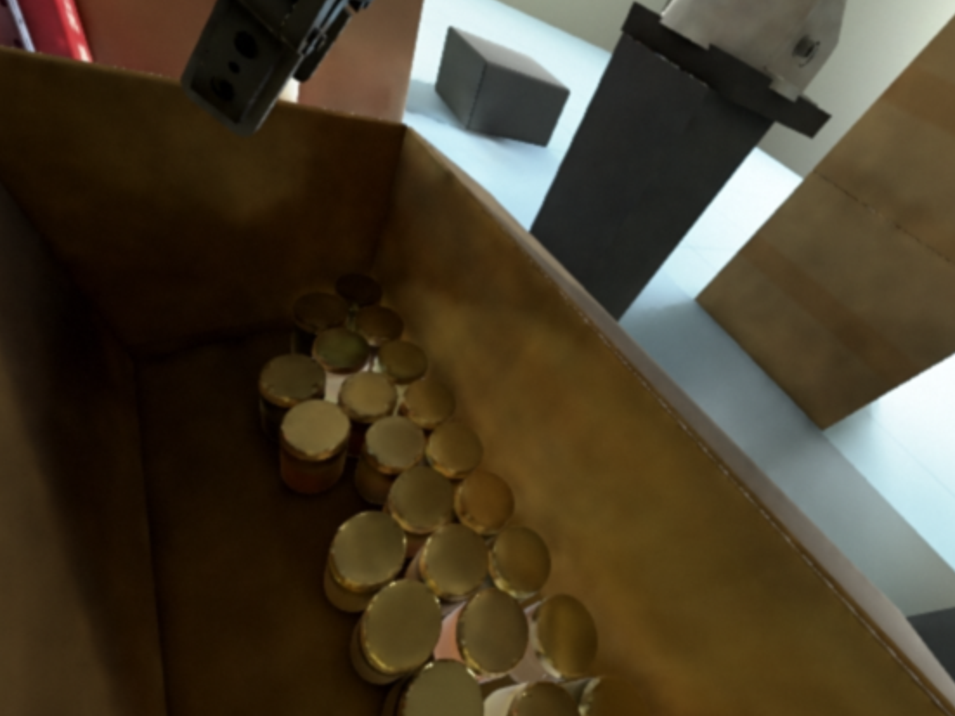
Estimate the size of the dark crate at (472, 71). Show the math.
Real size ≈ 37.9 cm
Opposite edges: (438, 69), (559, 116)
Size in pixels = √((559 - 438)² + (116 - 69)²) = 130 px
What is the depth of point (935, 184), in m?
0.616
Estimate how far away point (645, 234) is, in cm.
50.6
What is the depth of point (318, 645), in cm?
28.8
